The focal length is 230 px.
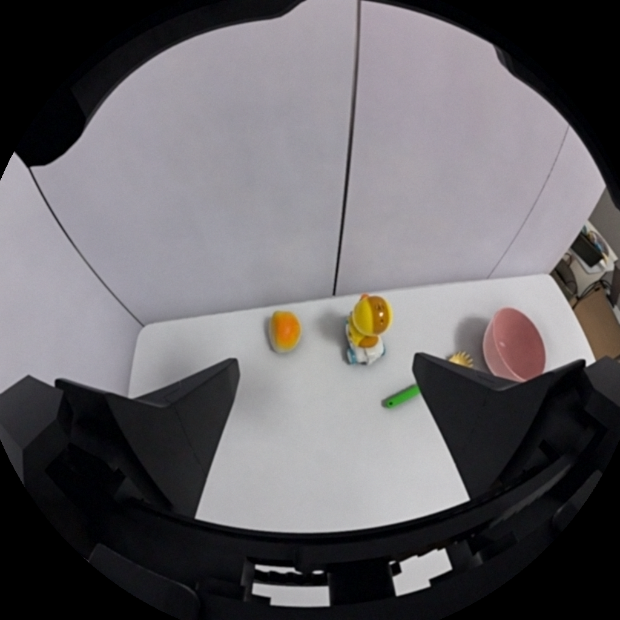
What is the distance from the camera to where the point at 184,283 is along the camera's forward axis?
0.334 meters

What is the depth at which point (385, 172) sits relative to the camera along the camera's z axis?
0.237m

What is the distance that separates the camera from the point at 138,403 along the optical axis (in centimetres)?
4.1

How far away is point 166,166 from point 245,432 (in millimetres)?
356

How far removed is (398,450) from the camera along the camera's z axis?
0.276 m

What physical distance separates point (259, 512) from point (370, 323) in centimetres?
30.3

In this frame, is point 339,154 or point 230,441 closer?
point 339,154

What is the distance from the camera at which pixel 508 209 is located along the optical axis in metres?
0.283

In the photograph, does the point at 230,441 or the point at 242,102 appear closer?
the point at 242,102

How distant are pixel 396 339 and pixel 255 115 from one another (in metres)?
0.378

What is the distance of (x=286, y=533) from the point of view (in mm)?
30

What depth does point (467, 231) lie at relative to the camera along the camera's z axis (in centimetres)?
32.8

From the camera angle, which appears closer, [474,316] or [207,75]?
[207,75]

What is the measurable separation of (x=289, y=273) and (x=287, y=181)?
15.5cm

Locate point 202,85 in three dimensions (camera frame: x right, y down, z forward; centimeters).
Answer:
(-9.9, -20.6, 12.4)

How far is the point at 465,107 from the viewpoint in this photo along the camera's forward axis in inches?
6.03

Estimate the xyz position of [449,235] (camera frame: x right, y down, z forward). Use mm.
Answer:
(240, -129, 334)

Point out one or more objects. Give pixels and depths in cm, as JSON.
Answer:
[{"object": "yellow duck toy", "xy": [370, 315], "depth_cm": 27.1}]
